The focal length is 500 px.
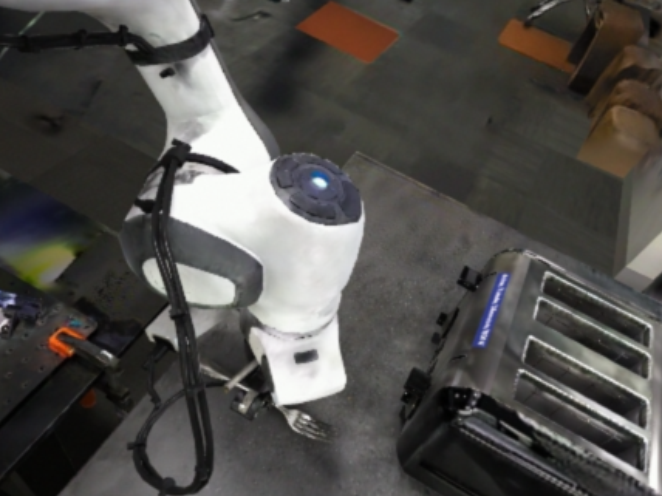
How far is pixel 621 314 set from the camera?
0.595 metres

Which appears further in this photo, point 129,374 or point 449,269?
point 129,374

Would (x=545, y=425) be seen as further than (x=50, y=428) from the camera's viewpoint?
No

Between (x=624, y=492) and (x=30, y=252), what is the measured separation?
824mm

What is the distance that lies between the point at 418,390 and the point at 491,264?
19.0cm

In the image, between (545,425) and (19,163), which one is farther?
(19,163)

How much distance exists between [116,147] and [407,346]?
1977 mm

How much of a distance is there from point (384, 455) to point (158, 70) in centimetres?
49.2

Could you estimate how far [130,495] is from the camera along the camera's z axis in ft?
1.724

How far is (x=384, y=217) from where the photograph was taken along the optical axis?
2.947 ft

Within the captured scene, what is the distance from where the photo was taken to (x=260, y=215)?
339mm

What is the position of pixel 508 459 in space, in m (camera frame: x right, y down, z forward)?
(0.171, 0.204, 0.469)

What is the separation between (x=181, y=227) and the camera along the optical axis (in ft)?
1.134

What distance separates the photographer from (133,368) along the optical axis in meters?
1.612

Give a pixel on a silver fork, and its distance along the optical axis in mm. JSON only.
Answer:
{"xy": [293, 417], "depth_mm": 600}

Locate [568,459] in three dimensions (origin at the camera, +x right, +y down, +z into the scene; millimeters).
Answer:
(223, 199, 454)

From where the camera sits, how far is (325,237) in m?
0.338

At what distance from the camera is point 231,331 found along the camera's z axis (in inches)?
26.77
